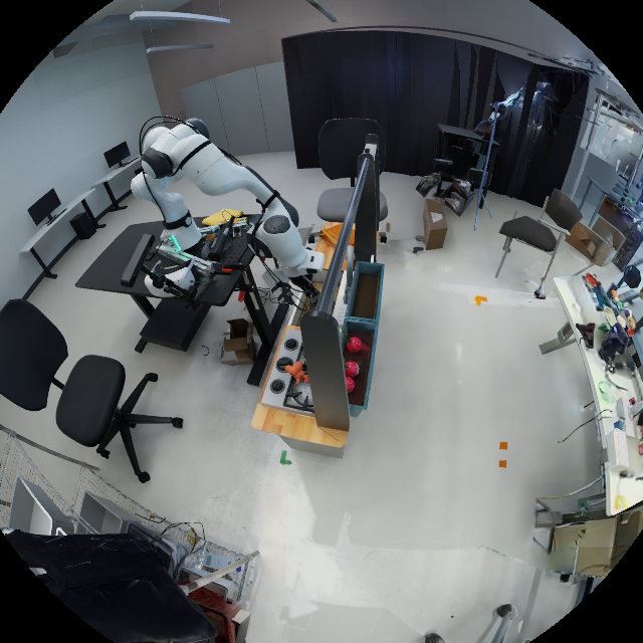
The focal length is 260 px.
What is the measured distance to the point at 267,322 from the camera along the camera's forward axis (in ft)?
4.843

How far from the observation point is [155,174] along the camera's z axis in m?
0.530

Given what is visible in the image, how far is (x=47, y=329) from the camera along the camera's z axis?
2.692ft

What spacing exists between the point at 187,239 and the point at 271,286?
21.18 inches

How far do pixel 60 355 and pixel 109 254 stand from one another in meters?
0.678

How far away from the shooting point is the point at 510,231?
59.32 inches

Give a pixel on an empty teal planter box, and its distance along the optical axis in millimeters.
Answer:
(370,269), 914 millimeters

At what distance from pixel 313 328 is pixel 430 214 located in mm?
2223

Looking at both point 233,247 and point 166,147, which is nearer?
point 166,147

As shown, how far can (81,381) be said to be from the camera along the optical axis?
3.052 feet

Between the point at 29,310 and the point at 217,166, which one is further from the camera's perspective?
the point at 29,310

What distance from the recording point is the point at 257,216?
48.06 inches

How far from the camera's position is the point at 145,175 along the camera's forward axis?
715 mm

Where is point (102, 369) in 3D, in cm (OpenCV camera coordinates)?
(-107.6, 23.5, 97.0)

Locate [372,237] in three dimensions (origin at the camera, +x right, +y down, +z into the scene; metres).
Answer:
(0.195, -0.322, 0.965)

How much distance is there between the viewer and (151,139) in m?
0.523

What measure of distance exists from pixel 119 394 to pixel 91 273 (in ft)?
2.546

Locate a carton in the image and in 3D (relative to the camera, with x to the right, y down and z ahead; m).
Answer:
(248, 353), at (-0.425, 0.185, 1.491)

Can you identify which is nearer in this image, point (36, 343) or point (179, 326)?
point (36, 343)
